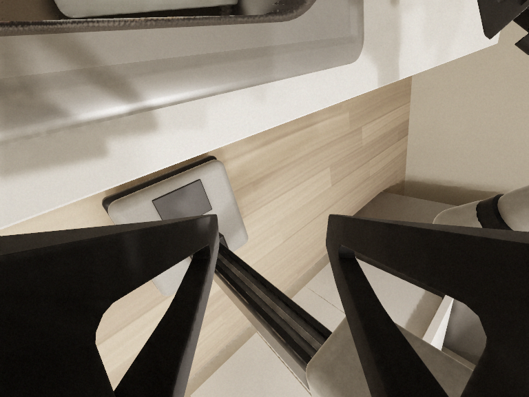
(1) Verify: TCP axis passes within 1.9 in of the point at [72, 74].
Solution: no
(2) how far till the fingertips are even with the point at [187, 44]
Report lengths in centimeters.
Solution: Something like 8.0 cm.
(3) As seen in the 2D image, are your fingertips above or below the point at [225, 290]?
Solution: The fingertips appear above the point at [225, 290] in the 2D image.
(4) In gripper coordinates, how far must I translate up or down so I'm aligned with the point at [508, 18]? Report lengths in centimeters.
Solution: The up/down move of the end effector in its own frame that lines it up with the point at [508, 18] is 10.9 cm up.
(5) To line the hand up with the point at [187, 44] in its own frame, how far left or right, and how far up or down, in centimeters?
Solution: The gripper should go 5.2 cm to the left and 8.6 cm up.
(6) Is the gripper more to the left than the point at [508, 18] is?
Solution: yes
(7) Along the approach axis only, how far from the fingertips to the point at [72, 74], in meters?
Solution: Roughly 0.041 m ahead of the tips.
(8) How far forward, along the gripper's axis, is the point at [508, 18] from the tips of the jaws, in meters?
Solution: The point at [508, 18] is 0.106 m ahead.
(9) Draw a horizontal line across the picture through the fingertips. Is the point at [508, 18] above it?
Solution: Yes.
